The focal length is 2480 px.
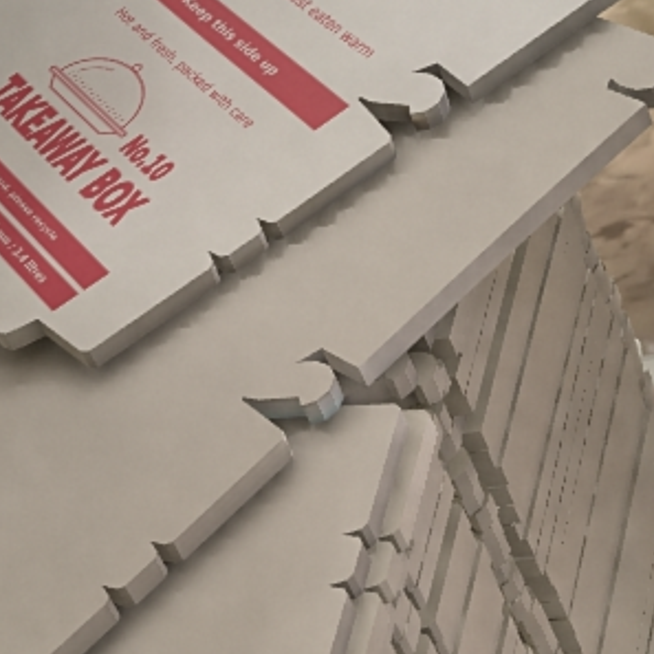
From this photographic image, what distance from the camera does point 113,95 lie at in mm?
1698

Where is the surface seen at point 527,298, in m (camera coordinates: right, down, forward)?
(0.132, -0.019, 1.640)

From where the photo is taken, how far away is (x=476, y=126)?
1.58 meters

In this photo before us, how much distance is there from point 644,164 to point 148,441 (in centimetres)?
92.5

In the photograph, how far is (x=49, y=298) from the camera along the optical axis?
5.165 feet

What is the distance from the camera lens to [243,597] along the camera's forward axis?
1.36 m

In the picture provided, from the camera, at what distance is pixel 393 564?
1.36m

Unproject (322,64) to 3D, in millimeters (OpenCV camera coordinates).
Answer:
(-3, -173, 1652)

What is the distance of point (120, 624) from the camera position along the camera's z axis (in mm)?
1384

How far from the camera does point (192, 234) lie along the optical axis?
1.58 meters

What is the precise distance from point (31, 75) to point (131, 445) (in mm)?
371

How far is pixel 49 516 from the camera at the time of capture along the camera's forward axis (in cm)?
145.1

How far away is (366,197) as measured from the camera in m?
1.57

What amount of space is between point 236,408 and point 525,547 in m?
0.24

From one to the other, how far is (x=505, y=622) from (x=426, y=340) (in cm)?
19.3

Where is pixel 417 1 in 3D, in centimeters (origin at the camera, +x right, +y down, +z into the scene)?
(6.0, -21.7, 166.6)

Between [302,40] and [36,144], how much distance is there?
193mm
